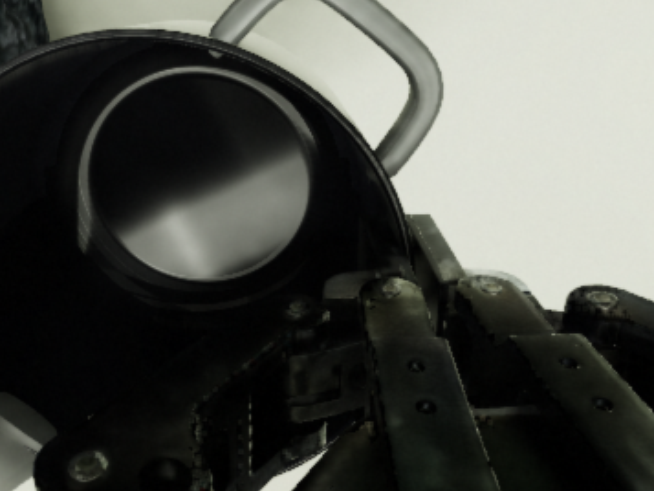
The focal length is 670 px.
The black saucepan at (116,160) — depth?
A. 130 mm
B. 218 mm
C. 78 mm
B
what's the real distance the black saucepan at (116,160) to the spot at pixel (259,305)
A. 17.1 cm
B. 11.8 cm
B
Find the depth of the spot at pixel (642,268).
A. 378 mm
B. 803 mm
A
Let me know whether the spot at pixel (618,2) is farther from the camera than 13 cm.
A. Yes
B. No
A
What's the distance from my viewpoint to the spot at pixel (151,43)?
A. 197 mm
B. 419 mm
A
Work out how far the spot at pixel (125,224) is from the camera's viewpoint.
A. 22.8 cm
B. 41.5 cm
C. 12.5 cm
A
